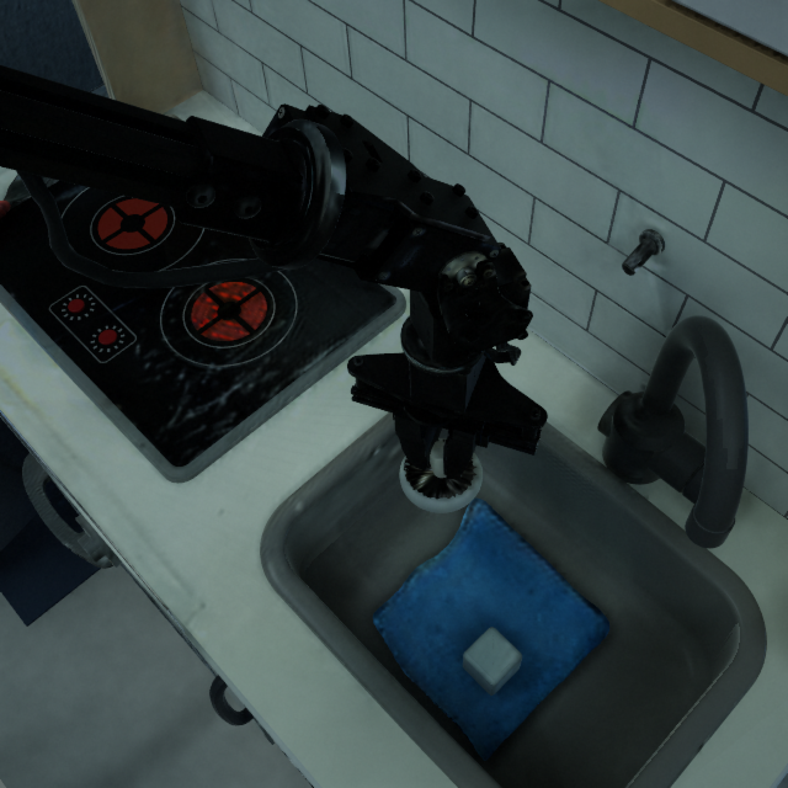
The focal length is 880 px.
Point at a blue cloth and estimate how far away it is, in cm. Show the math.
Pixel: (479, 563)
Endpoints: (419, 565), (550, 692)
Apparent size = √((550 - 419)² + (692 - 565)²) = 182 px
True size ≈ 10.7 cm
Distance from the camera = focal length × true size / apparent size = 880 × 10.7 / 182 = 51.7 cm
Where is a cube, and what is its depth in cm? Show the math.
Pixel: (490, 672)
Endpoints: (474, 642), (509, 678)
Apparent size = √((509 - 474)² + (678 - 642)²) = 50 px
True size ≈ 2.8 cm
Distance from the camera = focal length × true size / apparent size = 880 × 2.8 / 50 = 49.3 cm
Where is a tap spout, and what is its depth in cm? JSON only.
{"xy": [719, 361], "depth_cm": 37.1}
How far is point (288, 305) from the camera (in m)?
0.58
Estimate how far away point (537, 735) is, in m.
0.50
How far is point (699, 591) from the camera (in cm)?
48.4
